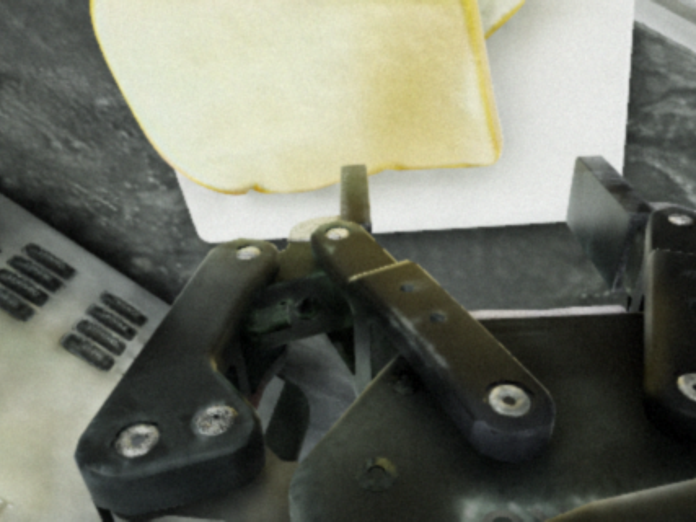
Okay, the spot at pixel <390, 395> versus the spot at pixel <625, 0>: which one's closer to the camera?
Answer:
The spot at pixel <390, 395>
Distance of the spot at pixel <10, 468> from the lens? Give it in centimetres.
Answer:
~21 centimeters
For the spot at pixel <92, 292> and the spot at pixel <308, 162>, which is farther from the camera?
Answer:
The spot at pixel <92, 292>
